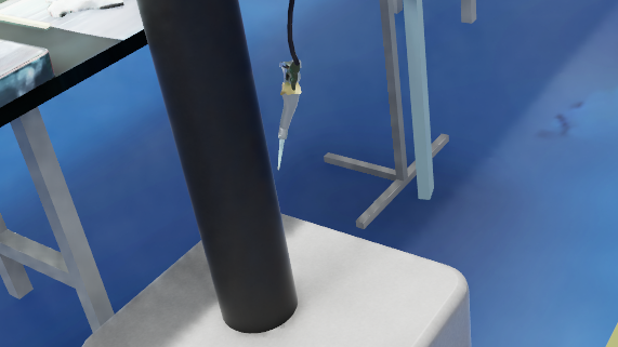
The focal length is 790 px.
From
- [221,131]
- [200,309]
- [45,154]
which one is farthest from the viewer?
[45,154]

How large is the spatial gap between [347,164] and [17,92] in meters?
1.219

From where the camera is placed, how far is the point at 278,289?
1.249 m

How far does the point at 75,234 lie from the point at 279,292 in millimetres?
513

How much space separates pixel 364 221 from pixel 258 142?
0.815 m

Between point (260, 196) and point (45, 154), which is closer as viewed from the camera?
point (260, 196)

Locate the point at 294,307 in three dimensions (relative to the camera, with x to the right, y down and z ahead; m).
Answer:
(-0.023, 0.221, 1.304)

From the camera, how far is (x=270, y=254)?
3.965 feet

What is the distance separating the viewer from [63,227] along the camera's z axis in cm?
152.5

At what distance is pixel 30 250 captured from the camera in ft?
5.594

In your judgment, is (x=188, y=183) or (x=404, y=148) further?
(x=404, y=148)

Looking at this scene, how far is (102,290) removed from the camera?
164.6 cm

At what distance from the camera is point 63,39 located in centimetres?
116.6

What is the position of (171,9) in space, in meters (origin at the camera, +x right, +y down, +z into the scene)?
(-0.170, -0.203, 0.977)

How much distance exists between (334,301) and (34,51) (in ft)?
2.012

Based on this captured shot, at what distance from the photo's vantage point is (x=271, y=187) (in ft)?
3.856

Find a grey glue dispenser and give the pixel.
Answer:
(290,77)

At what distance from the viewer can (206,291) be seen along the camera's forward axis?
1.380 m
